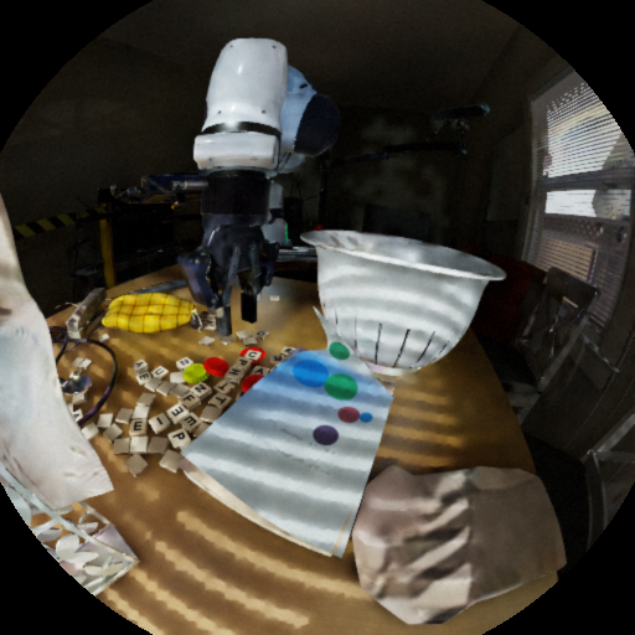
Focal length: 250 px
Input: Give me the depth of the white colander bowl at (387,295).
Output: Approx. 219 mm.
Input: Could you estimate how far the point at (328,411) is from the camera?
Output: Approx. 207 mm.
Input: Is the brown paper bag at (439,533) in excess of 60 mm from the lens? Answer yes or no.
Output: Yes.
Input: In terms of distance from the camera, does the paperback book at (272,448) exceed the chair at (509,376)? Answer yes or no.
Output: No.
